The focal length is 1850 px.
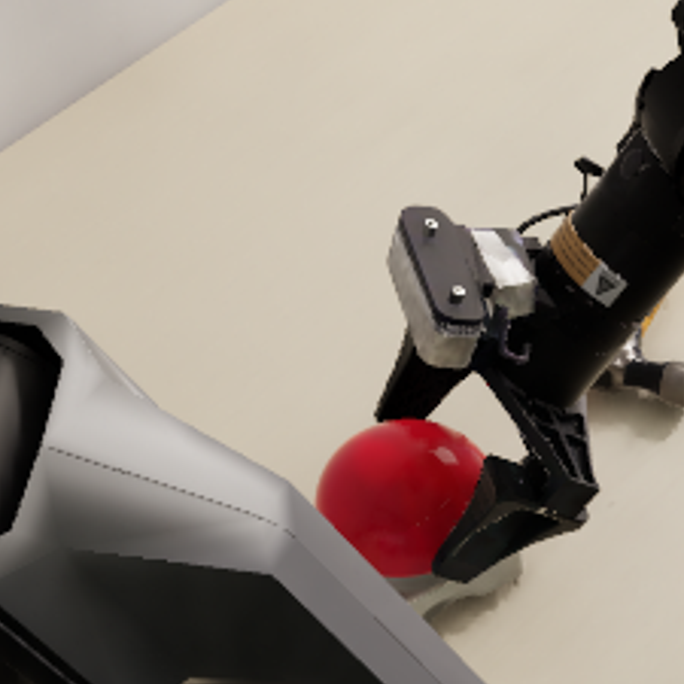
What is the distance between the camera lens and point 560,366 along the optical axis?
2.719 feet

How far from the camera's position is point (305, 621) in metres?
0.442

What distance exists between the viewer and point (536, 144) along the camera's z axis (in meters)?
1.176

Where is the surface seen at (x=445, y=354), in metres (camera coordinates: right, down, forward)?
(0.043, 0.005, 0.780)

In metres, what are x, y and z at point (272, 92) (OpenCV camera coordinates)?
(-0.045, -0.164, 1.251)

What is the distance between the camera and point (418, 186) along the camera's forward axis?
1157 mm

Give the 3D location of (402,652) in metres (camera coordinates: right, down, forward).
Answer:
(0.015, 0.079, 0.469)

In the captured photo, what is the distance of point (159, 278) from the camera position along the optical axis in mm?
1121

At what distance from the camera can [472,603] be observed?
2.963ft

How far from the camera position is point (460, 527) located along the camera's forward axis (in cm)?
83.9

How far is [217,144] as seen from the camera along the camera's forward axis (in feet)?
3.987

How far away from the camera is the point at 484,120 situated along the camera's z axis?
47.29 inches
